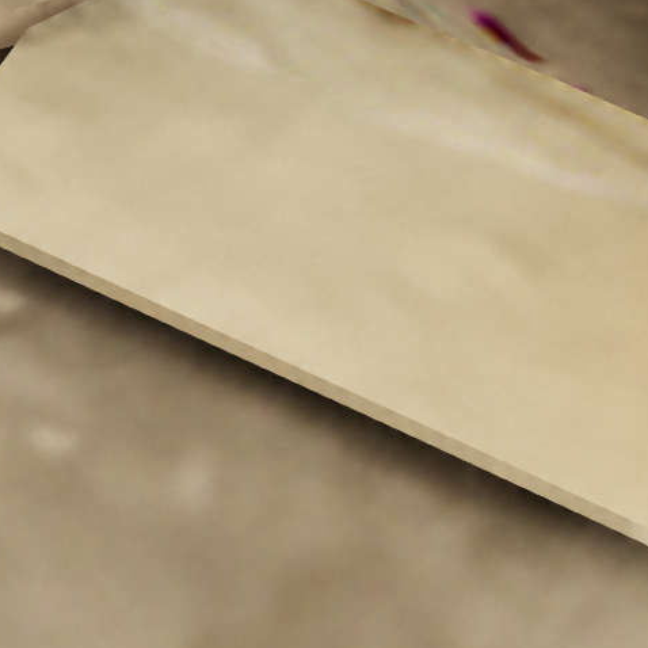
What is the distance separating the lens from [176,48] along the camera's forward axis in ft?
1.755

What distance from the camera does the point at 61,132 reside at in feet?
1.709

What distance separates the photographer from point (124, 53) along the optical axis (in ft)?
1.757

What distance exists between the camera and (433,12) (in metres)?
0.569

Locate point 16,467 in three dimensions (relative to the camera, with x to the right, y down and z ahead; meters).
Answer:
(-0.043, 0.020, 0.493)

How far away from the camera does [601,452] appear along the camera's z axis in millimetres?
457

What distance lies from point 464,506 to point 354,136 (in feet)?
0.226

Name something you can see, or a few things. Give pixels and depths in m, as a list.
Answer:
- offcut (235, 118): 0.519 m

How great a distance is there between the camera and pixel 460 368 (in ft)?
1.548

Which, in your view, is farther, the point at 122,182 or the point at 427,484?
the point at 122,182

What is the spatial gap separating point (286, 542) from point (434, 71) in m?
0.087

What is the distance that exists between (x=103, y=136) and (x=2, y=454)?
5.4 centimetres

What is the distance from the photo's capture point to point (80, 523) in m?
0.485

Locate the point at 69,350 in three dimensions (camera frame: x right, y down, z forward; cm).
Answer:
(-3.6, 0.4, 50.3)

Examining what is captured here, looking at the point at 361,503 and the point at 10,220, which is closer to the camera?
the point at 361,503

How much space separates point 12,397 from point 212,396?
3.0 centimetres

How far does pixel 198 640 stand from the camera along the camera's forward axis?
47.2 cm
